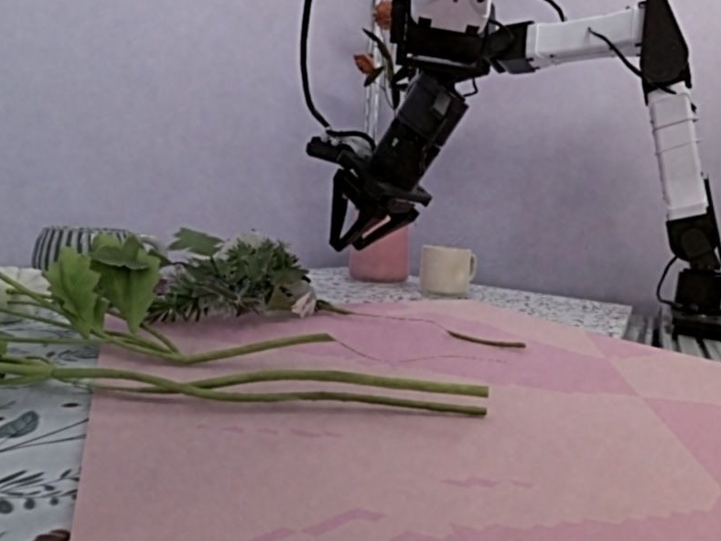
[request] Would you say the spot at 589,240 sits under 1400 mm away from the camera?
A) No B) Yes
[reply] B) Yes
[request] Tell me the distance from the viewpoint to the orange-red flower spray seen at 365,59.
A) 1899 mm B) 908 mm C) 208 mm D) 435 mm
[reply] B) 908 mm
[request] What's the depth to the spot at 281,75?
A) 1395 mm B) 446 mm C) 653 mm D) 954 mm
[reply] D) 954 mm
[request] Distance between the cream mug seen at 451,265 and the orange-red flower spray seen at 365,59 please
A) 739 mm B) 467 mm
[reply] B) 467 mm
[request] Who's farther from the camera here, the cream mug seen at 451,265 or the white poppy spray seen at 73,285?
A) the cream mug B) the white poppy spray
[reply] A) the cream mug
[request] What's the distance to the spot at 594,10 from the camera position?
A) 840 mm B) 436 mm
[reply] A) 840 mm
